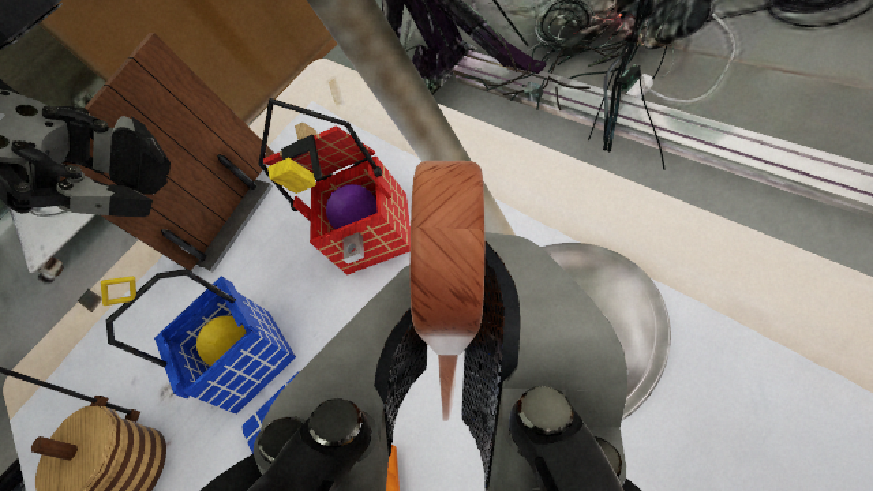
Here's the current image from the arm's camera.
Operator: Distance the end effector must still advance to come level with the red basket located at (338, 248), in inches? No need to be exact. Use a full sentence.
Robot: To be level with the red basket located at (338, 248), the gripper must still advance 10 inches.
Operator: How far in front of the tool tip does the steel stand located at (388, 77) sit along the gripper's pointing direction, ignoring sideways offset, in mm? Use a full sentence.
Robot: The fingertips would come level with the steel stand located at (388, 77) after a forward move of 89 millimetres.
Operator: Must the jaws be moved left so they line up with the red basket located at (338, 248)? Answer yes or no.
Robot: yes
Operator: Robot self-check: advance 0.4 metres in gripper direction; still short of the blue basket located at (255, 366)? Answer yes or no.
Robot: no
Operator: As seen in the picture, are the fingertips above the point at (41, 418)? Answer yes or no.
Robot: Yes.
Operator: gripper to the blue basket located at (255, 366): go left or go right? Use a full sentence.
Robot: Relative to the end effector, the blue basket located at (255, 366) falls on the left.
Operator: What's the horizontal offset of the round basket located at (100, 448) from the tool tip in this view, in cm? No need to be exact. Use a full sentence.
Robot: The off-center distance of the round basket located at (100, 448) from the gripper centerline is 28 centimetres to the left.
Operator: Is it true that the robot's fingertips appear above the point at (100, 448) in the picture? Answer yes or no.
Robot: Yes.
